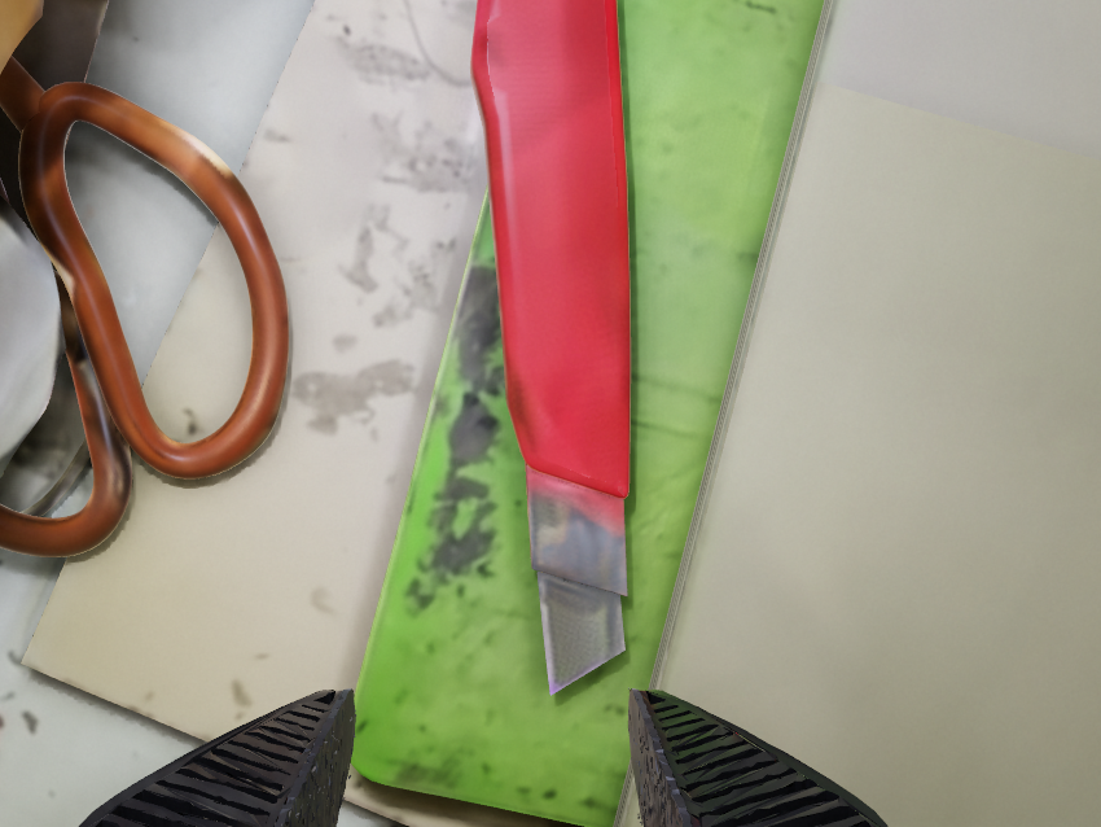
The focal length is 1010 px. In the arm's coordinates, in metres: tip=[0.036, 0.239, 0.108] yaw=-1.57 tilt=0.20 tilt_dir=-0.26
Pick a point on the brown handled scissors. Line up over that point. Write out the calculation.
Brown handled scissors: at (53, 219)
Where the gripper would land: (485, 601)
Error right in the picture ≈ -0.096 m
Error up in the picture ≈ 0.089 m
Picture right, in the arm's axes = (cos(yaw), sin(yaw)) = (cos(-1.57), sin(-1.57)) = (0.001, -1.000)
Picture up, in the arm's axes = (-sin(yaw), cos(yaw)) = (1.000, 0.001)
Move = error right × picture right + error up × picture up = -0.096 × (0.001, -1.000) + 0.089 × (1.000, 0.001) = (0.089, 0.096) m
Target = tip + move = (0.036, 0.239) + (0.089, 0.096) = (0.125, 0.335) m
Distance to move = √(0.089² + 0.096²) = 0.131 m
Lined up before moving (within 0.02 m)? 0.131 ≥ 0.02, so no
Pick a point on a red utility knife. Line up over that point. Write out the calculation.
Red utility knife: at (548, 243)
Where the gripper would land: (485, 601)
Error right in the picture ≈ 0.014 m
Error up in the picture ≈ 0.083 m
Picture right, in the arm's axes = (cos(yaw), sin(yaw)) = (cos(-1.57), sin(-1.57)) = (0.001, -1.000)
Picture up, in the arm's axes = (-sin(yaw), cos(yaw)) = (1.000, 0.001)
Move = error right × picture right + error up × picture up = 0.014 × (0.001, -1.000) + 0.083 × (1.000, 0.001) = (0.083, -0.014) m
Target = tip + move = (0.036, 0.239) + (0.083, -0.014) = (0.119, 0.225) m
Distance to move = √(0.083² + (-0.014)²) = 0.084 m
Lined up before moving (within 0.02 m)? 0.084 ≥ 0.02, so no
